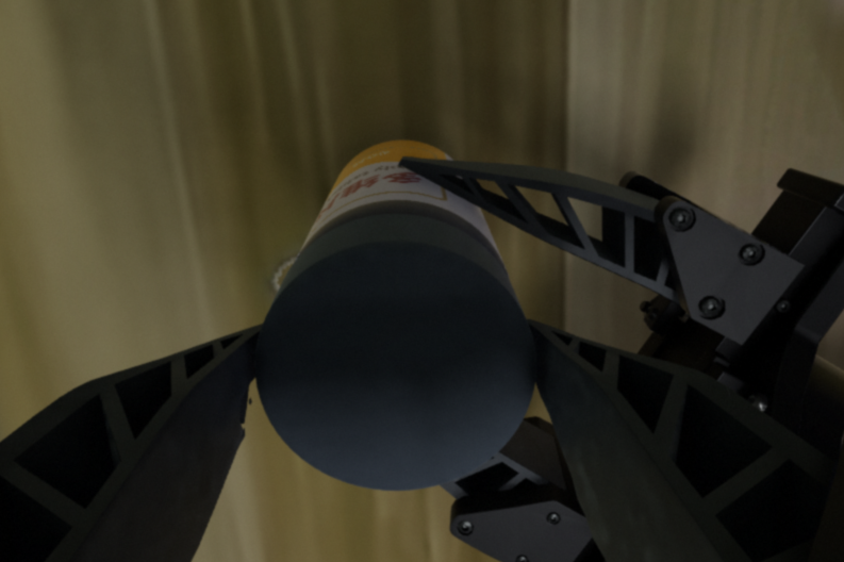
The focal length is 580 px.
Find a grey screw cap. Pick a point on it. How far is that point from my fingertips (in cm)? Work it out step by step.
Where the fingertips would meet: at (397, 331), depth ~ 11.9 cm
Grey screw cap: at (358, 335), depth ~ 10.3 cm
Forward = object depth - fingertip depth = 10.3 - 11.9 = -1.6 cm
Right of the fingertips ~ -0.7 cm
Down from the fingertips ~ -0.3 cm
Total distance = sqrt(forward**2 + right**2 + down**2) = sqrt((-1.6)**2 + (-0.7)**2 + (-0.3)**2) = 1.8 cm
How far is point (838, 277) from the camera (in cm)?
13.1
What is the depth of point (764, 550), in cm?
6.7
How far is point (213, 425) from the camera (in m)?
0.087
